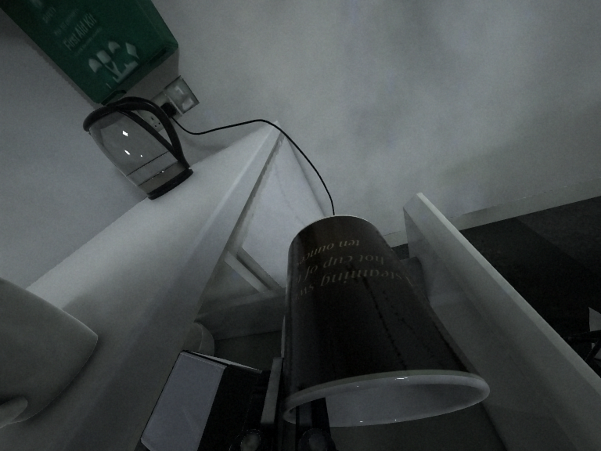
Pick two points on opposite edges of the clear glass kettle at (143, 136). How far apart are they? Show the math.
True size ≈ 19.8 cm
Edges: (112, 162), (168, 117)
Size in pixels = √((168 - 112)² + (162 - 117)²) = 72 px
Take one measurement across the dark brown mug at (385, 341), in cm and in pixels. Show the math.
True size ≈ 10.8 cm
Edges: (385, 239), (385, 423)
Size in pixels = 423 - 239 = 184 px
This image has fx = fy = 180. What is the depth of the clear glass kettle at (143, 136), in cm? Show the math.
Depth = focal length · true size / size in pixels = 180 · 19.8 / 72 = 49.5 cm
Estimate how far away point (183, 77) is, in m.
0.606
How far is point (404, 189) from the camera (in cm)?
84.7
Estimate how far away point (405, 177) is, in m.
0.809
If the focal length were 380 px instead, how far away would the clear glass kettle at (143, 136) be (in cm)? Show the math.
Depth = focal length · true size / size in pixels = 380 · 19.8 / 72 = 104.5 cm
